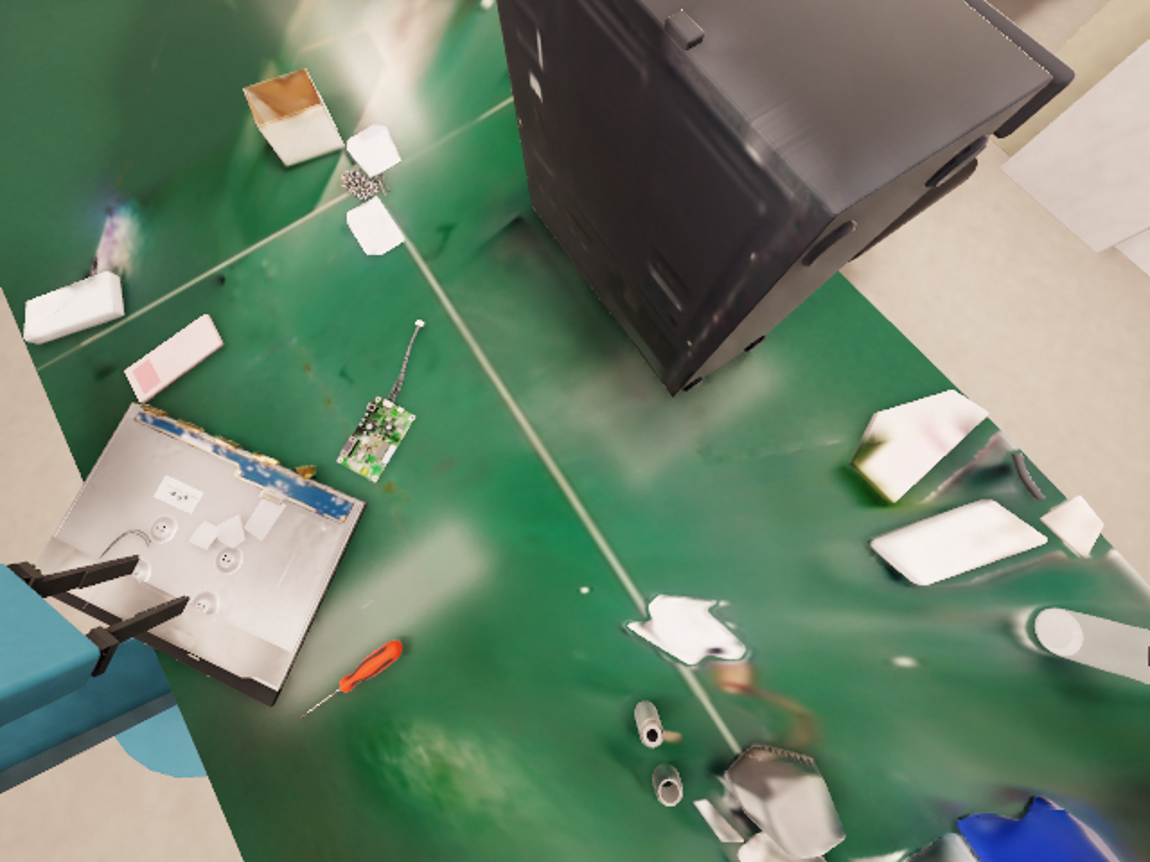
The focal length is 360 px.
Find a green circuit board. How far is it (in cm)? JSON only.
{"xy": [372, 442], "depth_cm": 54.0}
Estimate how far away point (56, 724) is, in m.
0.596
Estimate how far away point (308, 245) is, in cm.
61.3
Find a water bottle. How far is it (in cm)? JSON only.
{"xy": [1086, 633], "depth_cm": 42.9}
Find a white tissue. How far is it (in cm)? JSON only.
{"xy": [676, 625], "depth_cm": 48.2}
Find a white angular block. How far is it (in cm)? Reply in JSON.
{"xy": [893, 448], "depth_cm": 51.5}
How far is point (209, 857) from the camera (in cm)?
107.4
